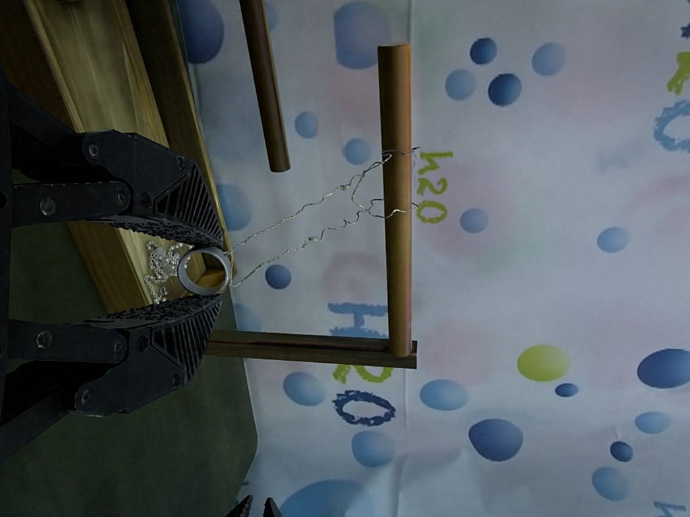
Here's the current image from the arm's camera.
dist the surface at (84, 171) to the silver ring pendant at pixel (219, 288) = 0.081 metres
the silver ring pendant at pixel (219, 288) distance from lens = 0.191 metres
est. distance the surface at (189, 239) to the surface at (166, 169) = 0.047 metres
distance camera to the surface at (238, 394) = 0.602 metres
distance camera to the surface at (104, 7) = 0.340 metres
